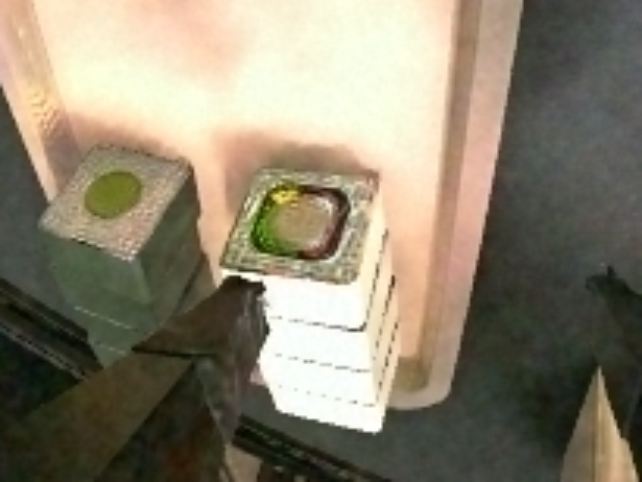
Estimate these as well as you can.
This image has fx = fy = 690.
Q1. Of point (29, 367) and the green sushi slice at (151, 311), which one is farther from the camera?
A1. point (29, 367)

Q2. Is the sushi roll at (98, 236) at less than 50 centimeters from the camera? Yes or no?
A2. yes

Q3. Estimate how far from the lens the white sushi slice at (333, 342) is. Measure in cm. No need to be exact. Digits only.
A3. 19

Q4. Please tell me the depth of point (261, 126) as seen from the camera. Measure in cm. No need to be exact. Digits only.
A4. 19

